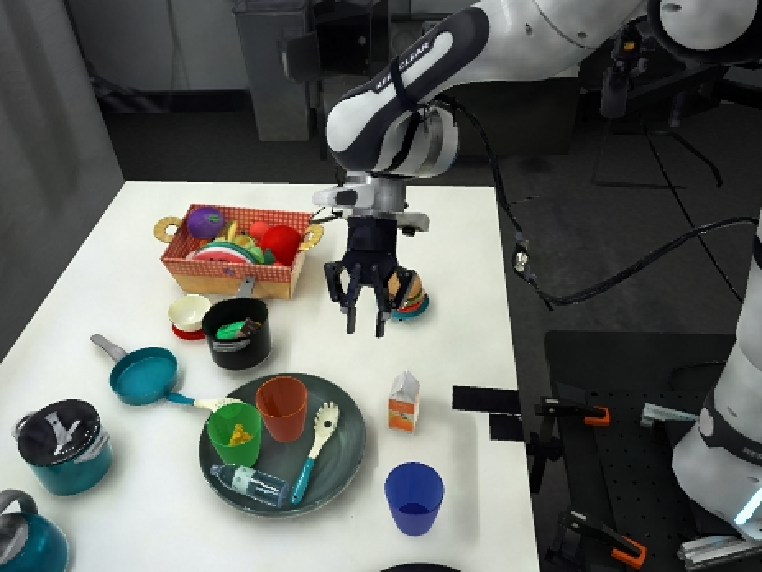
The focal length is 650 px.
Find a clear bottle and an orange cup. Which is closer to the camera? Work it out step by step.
Clear bottle: pixel (252, 485), depth ≈ 91.6 cm
Orange cup: pixel (273, 403), depth ≈ 102.6 cm
Depths: 91.6 < 102.6
Closer to the camera: clear bottle
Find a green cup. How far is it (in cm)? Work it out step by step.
Location: (248, 451)
Edge pixels: (234, 402), (234, 463)
Size in pixels = 463 − 402 = 61 px
Physical size ≈ 8.7 cm
Distance = focal length × physical size / size in pixels = 650 × 8.7 / 61 = 92.7 cm
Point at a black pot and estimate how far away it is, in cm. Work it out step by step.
Location: (238, 309)
Edge pixels: (227, 299), (252, 368)
Size in pixels = √((252 − 227)² + (368 − 299)²) = 73 px
Physical size ≈ 13.5 cm
Distance = focal length × physical size / size in pixels = 650 × 13.5 / 73 = 120.2 cm
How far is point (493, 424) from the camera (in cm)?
102.2
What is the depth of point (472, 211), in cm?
147.2
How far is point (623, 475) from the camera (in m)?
0.912
